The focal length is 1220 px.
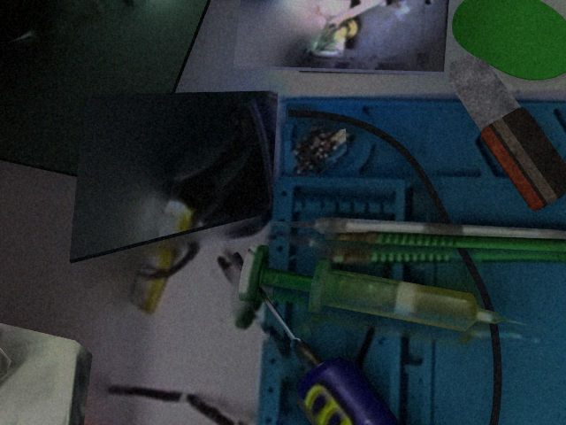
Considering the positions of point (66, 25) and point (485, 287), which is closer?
point (485, 287)

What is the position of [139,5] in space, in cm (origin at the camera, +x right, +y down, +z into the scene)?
(-8.4, -12.1, 71.3)

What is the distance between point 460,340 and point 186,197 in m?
0.165

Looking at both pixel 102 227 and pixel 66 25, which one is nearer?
pixel 102 227

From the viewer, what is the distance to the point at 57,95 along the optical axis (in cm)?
70.0

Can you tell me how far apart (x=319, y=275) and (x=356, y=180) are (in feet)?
0.217

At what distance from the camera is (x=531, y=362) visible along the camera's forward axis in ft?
2.058

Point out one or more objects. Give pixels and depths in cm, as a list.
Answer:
- silver craft knife (349,224): 64.5 cm
- prying blade (541,180): 65.1 cm
- syringe (374,293): 62.9 cm
- dark rectangular panel (145,141): 66.6 cm

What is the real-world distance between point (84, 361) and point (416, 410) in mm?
216

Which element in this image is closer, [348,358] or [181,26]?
[348,358]

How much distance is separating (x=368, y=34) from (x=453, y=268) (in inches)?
5.68

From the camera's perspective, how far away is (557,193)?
0.647 metres

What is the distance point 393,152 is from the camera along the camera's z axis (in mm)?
671

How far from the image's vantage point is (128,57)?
0.703m

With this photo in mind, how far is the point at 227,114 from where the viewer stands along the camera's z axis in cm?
67.4

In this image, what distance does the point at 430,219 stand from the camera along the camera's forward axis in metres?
0.657

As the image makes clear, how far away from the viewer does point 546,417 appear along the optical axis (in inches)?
24.32

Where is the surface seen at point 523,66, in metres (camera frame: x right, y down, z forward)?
(0.134, -0.081, 0.679)
